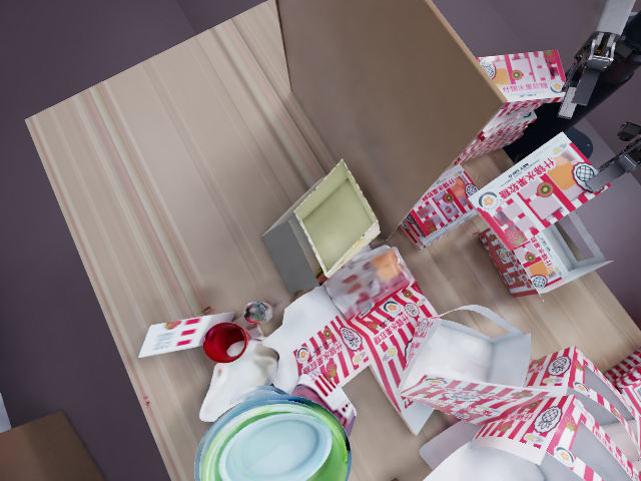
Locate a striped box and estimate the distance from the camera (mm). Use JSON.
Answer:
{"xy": [446, 368], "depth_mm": 933}

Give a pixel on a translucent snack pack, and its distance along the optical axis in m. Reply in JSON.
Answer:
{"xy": [367, 282], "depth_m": 1.026}

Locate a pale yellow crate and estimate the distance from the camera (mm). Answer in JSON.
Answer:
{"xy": [335, 229], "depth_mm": 956}

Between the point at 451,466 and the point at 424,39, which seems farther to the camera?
the point at 451,466

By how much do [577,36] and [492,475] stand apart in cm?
237.1

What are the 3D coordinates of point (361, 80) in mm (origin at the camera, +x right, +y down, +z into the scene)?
(75, -294, 668)

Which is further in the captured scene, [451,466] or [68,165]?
[68,165]

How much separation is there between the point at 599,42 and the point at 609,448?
74.2 centimetres

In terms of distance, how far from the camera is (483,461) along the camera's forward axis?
0.812m

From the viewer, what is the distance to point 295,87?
1.159m

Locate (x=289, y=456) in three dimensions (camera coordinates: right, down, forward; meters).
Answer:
(-0.066, 0.467, 0.784)

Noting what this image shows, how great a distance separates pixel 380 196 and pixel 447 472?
2.096 feet

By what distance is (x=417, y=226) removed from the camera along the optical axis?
102.9cm

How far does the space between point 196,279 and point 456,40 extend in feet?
3.085

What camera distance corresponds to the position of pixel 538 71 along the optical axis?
34.94 inches

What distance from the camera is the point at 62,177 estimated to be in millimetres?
1188

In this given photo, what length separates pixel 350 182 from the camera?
3.233ft

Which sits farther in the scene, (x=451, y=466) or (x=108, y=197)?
(x=108, y=197)

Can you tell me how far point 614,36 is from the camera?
1.931 ft

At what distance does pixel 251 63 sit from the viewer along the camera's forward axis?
49.82 inches
